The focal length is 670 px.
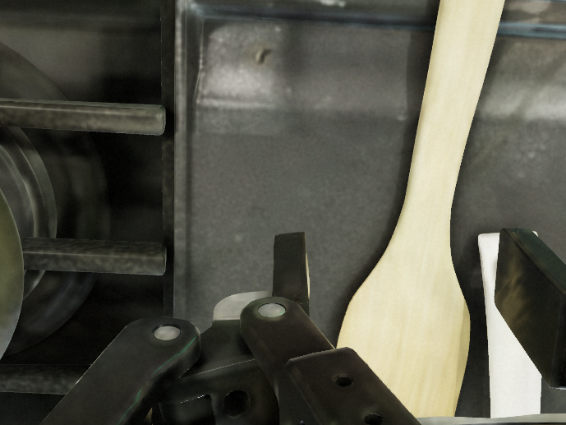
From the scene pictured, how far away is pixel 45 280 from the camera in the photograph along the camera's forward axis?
0.331 m

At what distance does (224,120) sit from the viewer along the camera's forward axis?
10.50 inches

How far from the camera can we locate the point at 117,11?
28.9 centimetres

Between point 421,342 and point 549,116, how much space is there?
10.8 cm

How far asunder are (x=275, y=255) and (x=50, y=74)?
7.96 inches

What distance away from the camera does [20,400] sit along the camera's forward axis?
361 millimetres

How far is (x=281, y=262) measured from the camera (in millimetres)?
147

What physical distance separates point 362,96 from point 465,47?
0.043m

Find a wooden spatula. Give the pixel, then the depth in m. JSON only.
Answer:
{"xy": [400, 318], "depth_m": 0.285}

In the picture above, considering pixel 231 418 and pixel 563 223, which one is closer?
pixel 231 418

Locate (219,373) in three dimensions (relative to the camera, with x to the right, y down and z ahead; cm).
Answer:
(-1.1, 2.7, 11.4)

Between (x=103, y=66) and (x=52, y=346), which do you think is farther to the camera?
(x=52, y=346)

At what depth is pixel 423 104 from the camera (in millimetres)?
258

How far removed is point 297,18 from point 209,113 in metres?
0.051

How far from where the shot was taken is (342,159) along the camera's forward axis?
0.272 meters

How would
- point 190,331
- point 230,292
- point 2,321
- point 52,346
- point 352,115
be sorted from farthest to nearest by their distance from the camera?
point 52,346
point 230,292
point 352,115
point 2,321
point 190,331

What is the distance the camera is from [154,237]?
33.2 centimetres

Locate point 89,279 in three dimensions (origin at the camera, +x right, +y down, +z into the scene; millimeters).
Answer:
(-98, 34, 338)
